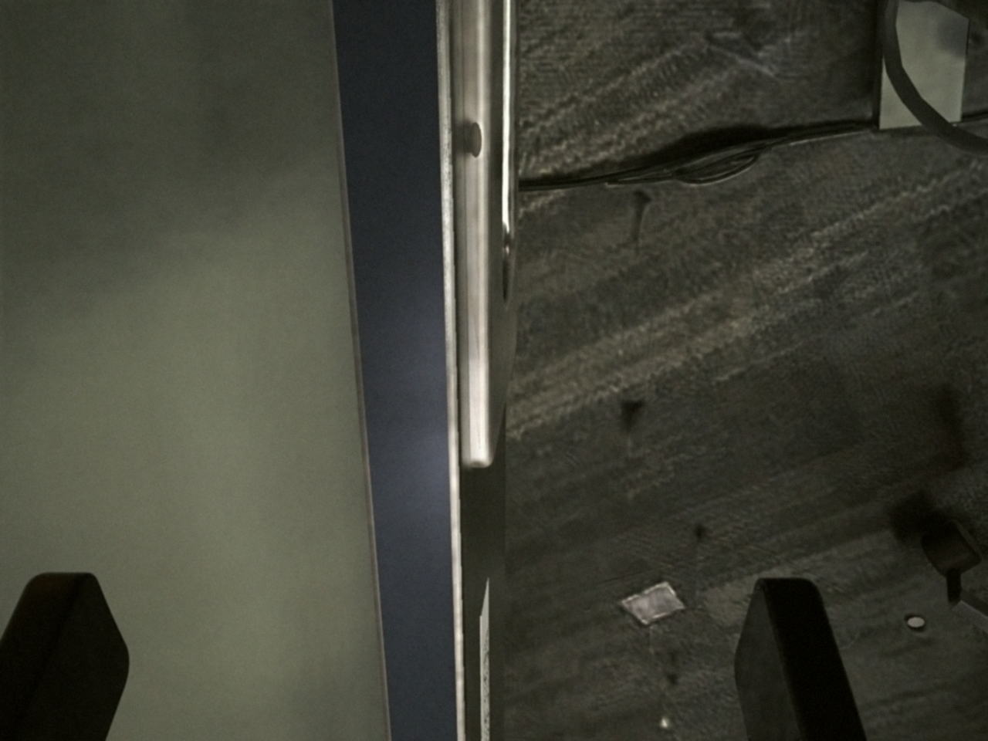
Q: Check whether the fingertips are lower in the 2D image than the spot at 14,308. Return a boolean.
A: True.
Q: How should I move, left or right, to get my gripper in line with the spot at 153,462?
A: Left.
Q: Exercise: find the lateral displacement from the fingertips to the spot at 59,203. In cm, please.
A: Left 9.6 centimetres.
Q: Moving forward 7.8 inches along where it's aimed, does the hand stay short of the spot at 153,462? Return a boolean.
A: False
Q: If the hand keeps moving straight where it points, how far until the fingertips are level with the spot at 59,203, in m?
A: 0.113 metres.
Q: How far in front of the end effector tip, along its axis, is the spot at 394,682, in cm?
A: 1.9 centimetres.
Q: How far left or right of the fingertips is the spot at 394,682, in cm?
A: Left 1.2 centimetres.
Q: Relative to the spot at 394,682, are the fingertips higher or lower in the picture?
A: Higher.
